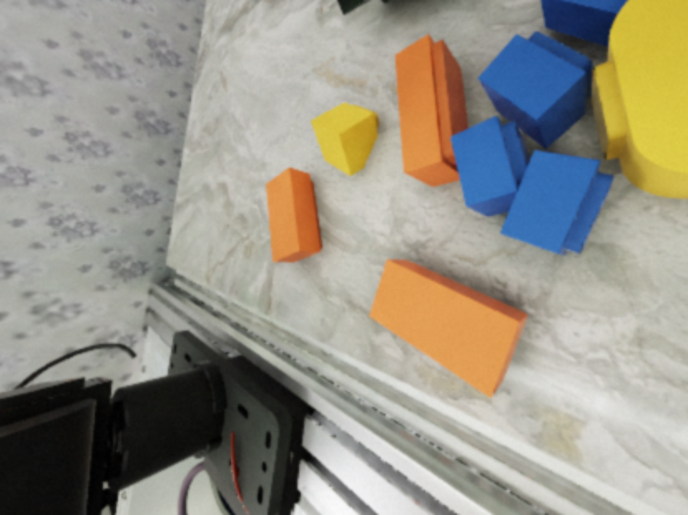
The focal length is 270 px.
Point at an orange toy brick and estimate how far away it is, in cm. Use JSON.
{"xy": [469, 343], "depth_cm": 10.9}
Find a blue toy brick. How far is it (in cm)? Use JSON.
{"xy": [535, 70], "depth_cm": 9.8}
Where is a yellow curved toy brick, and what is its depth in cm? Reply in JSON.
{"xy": [662, 85], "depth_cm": 7.7}
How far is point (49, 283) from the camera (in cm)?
36.1
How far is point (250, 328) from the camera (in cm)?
28.8
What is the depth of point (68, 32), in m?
0.36
